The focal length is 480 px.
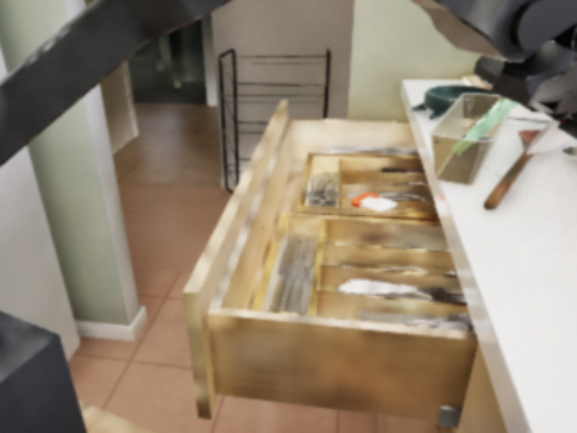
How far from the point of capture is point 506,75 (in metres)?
0.423

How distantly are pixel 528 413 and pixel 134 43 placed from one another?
34.2 cm

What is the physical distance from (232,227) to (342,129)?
632 millimetres

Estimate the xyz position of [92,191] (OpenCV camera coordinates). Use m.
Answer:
(-0.597, -0.074, 1.421)

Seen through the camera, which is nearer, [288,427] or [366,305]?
[366,305]

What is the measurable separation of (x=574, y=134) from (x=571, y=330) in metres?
0.235

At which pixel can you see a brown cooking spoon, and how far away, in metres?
[525,159], 0.673 metres

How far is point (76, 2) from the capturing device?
4.008ft

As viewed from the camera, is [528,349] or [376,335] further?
[376,335]

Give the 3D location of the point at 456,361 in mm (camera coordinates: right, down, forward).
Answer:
(178, 155, 533)

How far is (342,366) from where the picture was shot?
0.557m

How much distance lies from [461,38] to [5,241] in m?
1.190

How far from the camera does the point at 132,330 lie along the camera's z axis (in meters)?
1.650

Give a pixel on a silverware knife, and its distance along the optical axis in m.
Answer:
(285, 281), 0.739 m

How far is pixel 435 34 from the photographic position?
1120 mm

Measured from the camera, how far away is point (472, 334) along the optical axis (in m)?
0.525

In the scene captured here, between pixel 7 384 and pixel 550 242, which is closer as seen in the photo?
pixel 7 384

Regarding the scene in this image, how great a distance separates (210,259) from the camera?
0.567 metres

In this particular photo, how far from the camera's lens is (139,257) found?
2.146 meters
